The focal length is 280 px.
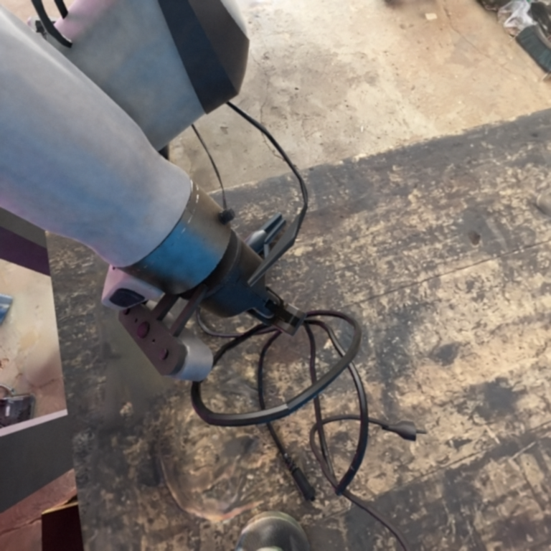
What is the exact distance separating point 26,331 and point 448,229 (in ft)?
5.721

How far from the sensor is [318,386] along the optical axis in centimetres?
20.2

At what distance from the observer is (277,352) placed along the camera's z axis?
0.502 m

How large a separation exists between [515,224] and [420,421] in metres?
0.451

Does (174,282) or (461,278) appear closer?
(174,282)

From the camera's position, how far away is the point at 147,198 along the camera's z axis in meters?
0.173

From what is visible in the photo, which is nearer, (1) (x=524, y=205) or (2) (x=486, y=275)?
(2) (x=486, y=275)

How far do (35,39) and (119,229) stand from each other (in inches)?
3.64

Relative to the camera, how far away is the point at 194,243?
0.199m

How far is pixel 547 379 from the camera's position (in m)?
0.516

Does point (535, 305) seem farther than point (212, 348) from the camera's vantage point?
Yes

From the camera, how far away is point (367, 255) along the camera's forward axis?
1.834 feet

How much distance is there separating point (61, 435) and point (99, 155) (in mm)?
825

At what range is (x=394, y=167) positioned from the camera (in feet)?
2.016

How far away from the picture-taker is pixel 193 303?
0.227 metres

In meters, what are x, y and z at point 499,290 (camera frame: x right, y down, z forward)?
(0.437, 0.029, 0.556)

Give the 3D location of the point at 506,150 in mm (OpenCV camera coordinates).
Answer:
(520, -282, 642)

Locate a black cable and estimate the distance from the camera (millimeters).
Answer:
(282, 411), 189 millimeters
